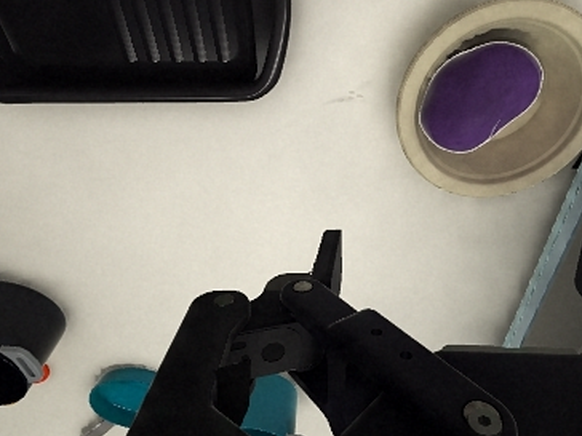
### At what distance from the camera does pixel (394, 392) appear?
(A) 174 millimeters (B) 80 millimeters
B

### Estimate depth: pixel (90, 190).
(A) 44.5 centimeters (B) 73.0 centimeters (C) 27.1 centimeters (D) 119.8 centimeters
A

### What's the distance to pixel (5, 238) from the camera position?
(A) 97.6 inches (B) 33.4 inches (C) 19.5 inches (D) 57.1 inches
C

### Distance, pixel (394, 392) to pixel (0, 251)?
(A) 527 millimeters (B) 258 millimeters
A

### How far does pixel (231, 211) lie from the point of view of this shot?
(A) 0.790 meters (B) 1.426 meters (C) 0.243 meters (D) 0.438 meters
D

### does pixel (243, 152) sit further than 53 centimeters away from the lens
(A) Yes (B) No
B

